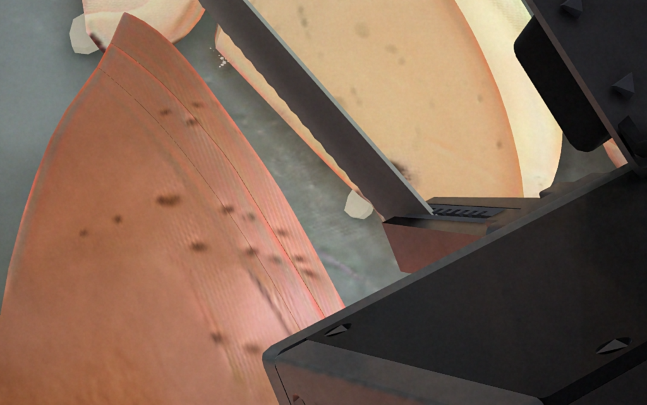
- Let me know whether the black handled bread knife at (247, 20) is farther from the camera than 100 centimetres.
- Nope
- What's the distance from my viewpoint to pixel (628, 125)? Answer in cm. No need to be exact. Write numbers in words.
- Twenty-seven centimetres
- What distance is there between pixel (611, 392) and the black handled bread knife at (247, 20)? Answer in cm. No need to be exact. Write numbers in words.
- Twenty-five centimetres
